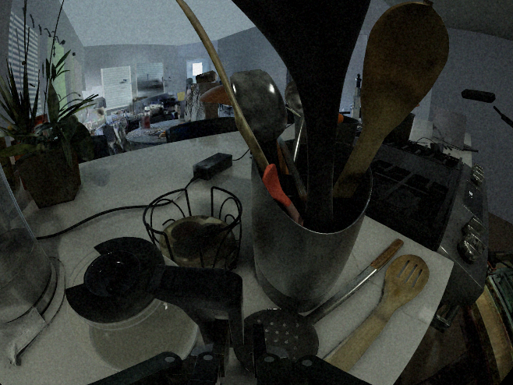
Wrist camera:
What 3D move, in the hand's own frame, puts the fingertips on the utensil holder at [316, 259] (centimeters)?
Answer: right by 5.5 cm, up by 5.1 cm and forward by 1.7 cm
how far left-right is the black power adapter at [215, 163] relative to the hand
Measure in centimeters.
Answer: left by 7.9 cm
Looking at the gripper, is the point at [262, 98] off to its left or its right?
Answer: right
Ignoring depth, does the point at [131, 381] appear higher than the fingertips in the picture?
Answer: no
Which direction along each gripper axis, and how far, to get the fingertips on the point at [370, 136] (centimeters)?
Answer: right by 9.9 cm, up by 14.2 cm and forward by 1.0 cm
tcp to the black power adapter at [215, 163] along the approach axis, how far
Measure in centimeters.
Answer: about 39.6 cm
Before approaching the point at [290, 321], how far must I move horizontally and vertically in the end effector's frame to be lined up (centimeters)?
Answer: right by 4.8 cm and down by 3.6 cm
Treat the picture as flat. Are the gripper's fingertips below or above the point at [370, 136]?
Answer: below
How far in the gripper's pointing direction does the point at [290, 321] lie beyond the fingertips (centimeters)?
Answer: about 7.4 cm
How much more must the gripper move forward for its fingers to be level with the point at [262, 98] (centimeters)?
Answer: about 10.3 cm
